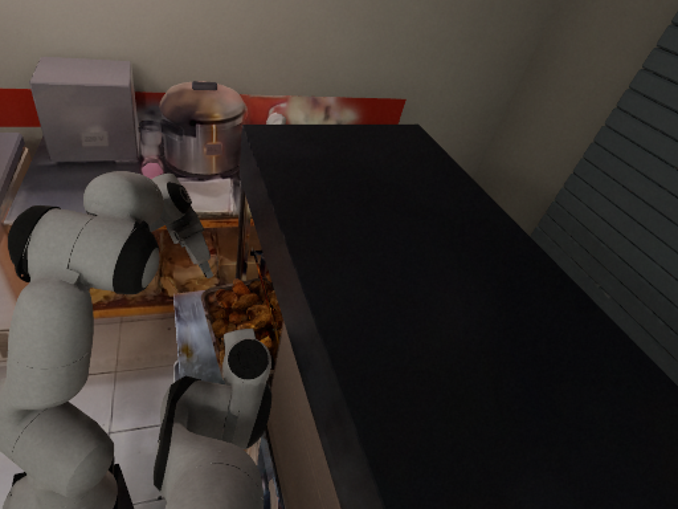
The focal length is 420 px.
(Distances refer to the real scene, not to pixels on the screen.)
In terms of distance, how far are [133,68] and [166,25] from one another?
0.265 m

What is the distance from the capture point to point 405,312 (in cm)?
61.7

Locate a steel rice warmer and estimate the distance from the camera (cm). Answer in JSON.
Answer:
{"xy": [211, 106], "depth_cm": 176.0}

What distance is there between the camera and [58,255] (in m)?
0.582

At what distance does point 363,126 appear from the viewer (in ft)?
3.392

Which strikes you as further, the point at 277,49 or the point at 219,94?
the point at 277,49

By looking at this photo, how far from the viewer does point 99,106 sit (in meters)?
1.711

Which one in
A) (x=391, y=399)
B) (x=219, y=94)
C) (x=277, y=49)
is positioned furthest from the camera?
(x=277, y=49)

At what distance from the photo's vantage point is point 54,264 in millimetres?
583

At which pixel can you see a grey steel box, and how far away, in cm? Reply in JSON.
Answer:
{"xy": [93, 113], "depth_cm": 172.0}

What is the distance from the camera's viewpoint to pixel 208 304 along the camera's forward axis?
1138mm

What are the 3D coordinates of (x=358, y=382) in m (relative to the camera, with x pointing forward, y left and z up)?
(0.519, -0.022, -0.152)

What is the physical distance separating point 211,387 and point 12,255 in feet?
1.216

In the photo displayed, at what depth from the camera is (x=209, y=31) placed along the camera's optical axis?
6.402ft

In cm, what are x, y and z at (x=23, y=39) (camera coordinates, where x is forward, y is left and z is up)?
(170.6, 139.0, 94.8)

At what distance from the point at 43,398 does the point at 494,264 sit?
0.732 metres

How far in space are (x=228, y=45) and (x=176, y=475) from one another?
204.3 cm

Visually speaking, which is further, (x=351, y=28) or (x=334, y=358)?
(x=351, y=28)

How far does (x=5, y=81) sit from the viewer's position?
1.792 metres
